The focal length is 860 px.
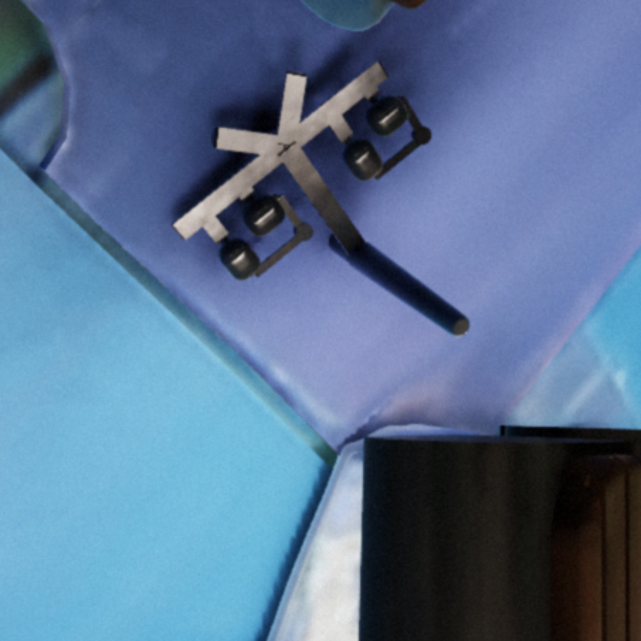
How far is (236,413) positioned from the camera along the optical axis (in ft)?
0.620

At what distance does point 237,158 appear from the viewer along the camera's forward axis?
0.532 ft

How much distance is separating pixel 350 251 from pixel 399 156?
0.021 metres

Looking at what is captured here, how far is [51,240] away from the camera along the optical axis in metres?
0.153

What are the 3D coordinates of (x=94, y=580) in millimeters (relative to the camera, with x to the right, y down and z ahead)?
(-48, 55, 185)

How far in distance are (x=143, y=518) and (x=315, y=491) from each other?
45mm

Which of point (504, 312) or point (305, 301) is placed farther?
point (504, 312)

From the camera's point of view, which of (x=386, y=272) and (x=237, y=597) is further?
(x=237, y=597)

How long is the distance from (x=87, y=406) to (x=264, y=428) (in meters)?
0.043

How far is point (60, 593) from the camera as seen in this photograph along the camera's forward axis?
181 millimetres

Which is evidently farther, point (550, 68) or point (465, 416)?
point (465, 416)

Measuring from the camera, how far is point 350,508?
206mm

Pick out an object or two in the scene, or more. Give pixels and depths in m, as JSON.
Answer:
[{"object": "black plastic sprue", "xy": [343, 234], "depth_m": 0.167}]

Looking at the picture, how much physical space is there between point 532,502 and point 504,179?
16.5cm

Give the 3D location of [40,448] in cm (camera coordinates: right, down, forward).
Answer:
(-5.3, 2.4, 16.6)

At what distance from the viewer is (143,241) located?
0.158 meters

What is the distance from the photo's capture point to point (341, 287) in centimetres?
18.7

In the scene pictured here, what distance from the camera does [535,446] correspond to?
47 mm
